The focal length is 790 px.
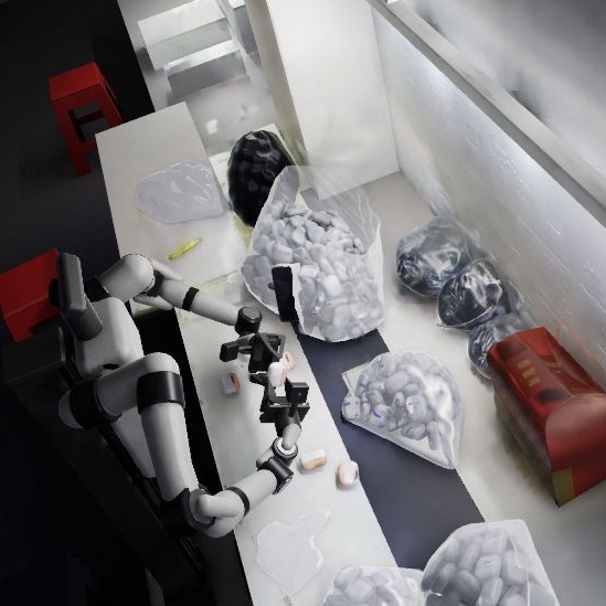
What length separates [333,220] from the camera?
219.5cm

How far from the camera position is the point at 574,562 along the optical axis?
152.1cm

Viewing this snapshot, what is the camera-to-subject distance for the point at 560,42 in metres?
1.268

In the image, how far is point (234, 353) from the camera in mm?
1882

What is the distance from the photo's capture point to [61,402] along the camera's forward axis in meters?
1.524

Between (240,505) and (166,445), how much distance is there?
7.51 inches

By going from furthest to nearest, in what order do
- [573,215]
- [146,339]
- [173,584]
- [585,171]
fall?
[146,339] → [173,584] → [573,215] → [585,171]

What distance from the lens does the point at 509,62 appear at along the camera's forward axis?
58.08 inches

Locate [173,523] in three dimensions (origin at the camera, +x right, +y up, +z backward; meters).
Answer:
(-0.226, -0.386, -1.377)

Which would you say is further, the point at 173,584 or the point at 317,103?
the point at 317,103

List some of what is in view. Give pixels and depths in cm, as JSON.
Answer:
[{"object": "flat clear bag", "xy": [285, 553], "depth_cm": 166.6}, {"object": "black plastic bag", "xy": [418, 264], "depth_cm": 206.6}, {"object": "empty translucent bag", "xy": [199, 189], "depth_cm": 266.8}]

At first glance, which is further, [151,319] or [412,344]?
[151,319]

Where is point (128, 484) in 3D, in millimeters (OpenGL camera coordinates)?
(-409, -424, -1849)

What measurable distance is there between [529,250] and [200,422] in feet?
5.401

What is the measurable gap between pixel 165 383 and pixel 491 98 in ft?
2.520

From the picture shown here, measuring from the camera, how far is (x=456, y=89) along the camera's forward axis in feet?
5.890

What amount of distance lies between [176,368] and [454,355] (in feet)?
2.525

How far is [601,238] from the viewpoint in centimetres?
138.2
